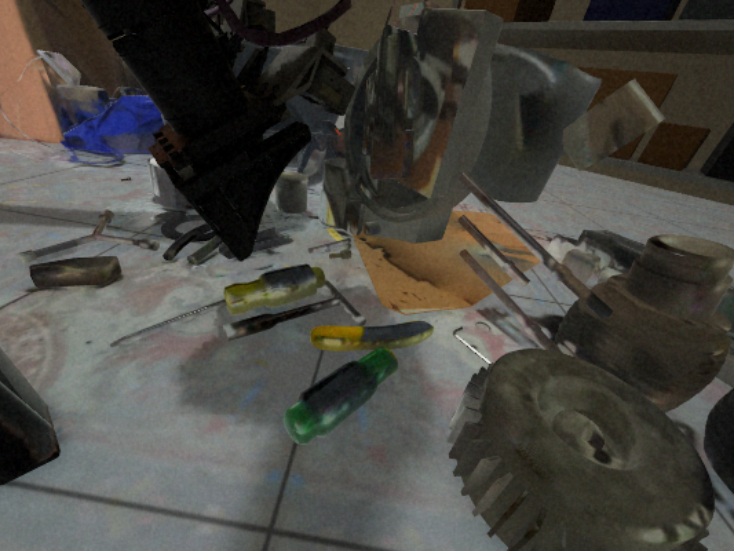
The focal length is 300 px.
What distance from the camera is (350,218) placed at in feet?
1.577

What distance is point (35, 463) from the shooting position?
0.169m

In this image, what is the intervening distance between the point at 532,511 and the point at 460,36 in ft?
1.158

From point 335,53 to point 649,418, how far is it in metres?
0.785

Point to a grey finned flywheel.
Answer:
[557,426]

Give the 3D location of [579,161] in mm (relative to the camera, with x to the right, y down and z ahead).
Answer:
(208, -112, 300)

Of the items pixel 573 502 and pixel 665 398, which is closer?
pixel 573 502

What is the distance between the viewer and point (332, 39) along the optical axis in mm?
251

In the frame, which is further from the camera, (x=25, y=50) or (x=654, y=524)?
(x=25, y=50)

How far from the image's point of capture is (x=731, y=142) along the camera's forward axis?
1.033m

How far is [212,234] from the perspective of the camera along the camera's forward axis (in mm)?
431

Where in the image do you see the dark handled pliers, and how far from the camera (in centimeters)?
[178,244], 37.7 centimeters

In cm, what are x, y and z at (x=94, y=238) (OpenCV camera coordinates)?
(-34.5, -4.6, 37.0)

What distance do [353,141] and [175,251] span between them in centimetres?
29.1

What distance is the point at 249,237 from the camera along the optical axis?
0.254 meters

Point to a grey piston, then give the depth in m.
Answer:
[289, 186], 0.522 m

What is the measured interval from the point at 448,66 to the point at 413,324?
0.248 metres

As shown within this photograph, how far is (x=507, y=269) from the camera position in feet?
1.015

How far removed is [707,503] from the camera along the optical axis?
0.492ft
